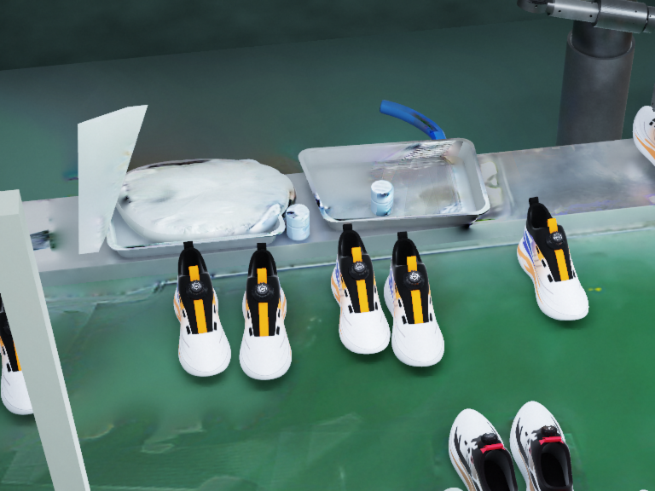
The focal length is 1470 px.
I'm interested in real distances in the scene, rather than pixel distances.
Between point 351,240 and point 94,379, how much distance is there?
584 mm

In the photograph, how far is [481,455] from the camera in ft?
8.349

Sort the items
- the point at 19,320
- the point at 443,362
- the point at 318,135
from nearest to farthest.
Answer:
the point at 19,320, the point at 443,362, the point at 318,135

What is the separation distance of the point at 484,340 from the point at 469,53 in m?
2.119

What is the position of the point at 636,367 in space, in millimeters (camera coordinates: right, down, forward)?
(599, 237, 2859)

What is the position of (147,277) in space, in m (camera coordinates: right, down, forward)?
(-0.373, 0.067, 3.067)

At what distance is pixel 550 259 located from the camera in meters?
2.949

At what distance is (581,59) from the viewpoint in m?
3.388

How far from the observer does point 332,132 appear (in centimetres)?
456.0

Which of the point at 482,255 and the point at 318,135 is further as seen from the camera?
the point at 318,135

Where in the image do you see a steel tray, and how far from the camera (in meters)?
(426, 177), 3.223 meters

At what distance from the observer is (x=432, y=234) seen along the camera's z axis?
310.9 cm

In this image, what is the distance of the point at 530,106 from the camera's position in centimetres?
464.3

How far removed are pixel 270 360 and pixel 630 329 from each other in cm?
72.5

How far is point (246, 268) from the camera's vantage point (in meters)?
3.082

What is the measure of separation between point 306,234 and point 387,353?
0.335 metres

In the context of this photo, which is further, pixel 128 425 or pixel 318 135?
pixel 318 135

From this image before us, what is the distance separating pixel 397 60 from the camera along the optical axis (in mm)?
4842
